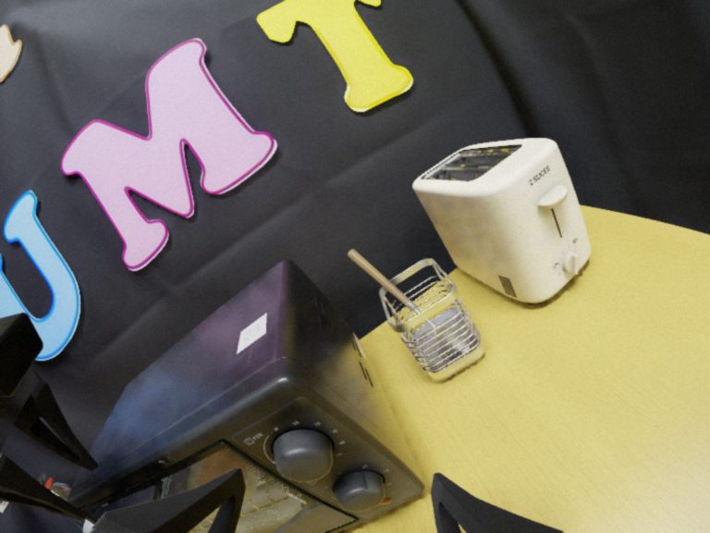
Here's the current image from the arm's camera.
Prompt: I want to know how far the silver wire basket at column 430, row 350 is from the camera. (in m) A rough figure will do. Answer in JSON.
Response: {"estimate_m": 0.38}

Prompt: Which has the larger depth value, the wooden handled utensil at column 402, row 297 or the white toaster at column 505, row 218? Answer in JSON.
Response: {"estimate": "wooden handled utensil"}

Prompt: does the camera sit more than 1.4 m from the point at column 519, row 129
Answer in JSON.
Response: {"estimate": false}

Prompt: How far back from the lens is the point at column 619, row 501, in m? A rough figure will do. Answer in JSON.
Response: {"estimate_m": 0.12}

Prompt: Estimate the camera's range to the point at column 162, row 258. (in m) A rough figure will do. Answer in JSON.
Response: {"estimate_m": 0.50}

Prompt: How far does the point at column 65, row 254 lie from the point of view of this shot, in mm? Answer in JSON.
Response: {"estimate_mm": 428}

